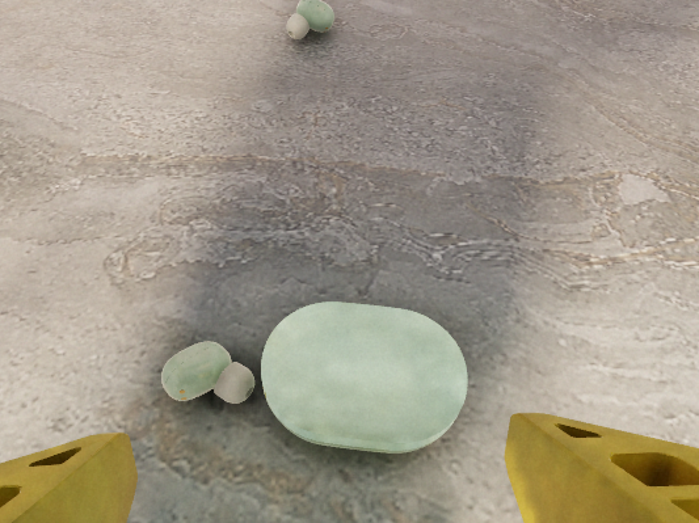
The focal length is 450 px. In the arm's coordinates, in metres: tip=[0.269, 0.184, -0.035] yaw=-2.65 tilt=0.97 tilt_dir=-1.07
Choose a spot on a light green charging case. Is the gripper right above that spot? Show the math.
Light green charging case: pixel (382, 362)
Going straight down, the gripper lands at: (327, 479)
Gap right in the image ~ 0.016 m
Gap up in the image ~ 0.026 m
Image right, in the arm's axes = (cos(yaw), sin(yaw)) = (cos(-2.65), sin(-2.65)) = (-0.882, -0.472)
Image up, in the arm's axes = (-sin(yaw), cos(yaw)) = (0.472, -0.882)
Move = gap right * image right + gap up * image up = 0.016 * (-0.882, -0.472) + 0.026 * (0.472, -0.882) = (-0.002, -0.030) m
Goal = tip + move = (0.269, 0.184) + (-0.002, -0.030) = (0.267, 0.154) m
Distance to move = sqrt((-0.002)**2 + (-0.030)**2) = 0.030 m
Lined up (within 0.02 m)? 0.030 >= 0.02, so no
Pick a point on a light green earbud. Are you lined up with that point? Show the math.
Light green earbud: pixel (184, 374)
Going straight down, the gripper lands at: (327, 479)
Gap right in the image ~ -0.042 m
Gap up in the image ~ 0.029 m
Image right, in the arm's axes = (cos(yaw), sin(yaw)) = (cos(-2.65), sin(-2.65)) = (-0.882, -0.472)
Image up, in the arm's axes = (-sin(yaw), cos(yaw)) = (0.472, -0.882)
Move = gap right * image right + gap up * image up = -0.042 * (-0.882, -0.472) + 0.029 * (0.472, -0.882) = (0.051, -0.006) m
Goal = tip + move = (0.269, 0.184) + (0.051, -0.006) = (0.320, 0.178) m
Distance to move = sqrt(0.051**2 + (-0.006)**2) = 0.051 m
Lined up (within 0.02 m)? 0.051 >= 0.02, so no
